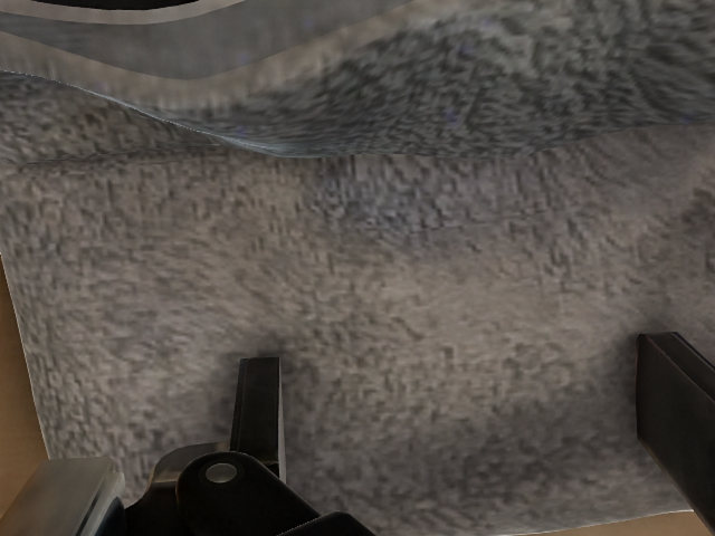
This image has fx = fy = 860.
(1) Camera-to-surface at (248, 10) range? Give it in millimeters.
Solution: 102 mm
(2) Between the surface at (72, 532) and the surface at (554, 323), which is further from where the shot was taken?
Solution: the surface at (554, 323)
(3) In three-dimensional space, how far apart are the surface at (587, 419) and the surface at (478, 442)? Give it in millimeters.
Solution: 22 mm
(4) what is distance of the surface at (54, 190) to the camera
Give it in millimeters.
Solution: 144 mm
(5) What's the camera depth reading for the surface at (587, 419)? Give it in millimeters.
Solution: 166 mm
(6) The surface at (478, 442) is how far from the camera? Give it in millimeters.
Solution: 165 mm
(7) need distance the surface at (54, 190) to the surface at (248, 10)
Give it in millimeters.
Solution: 59 mm
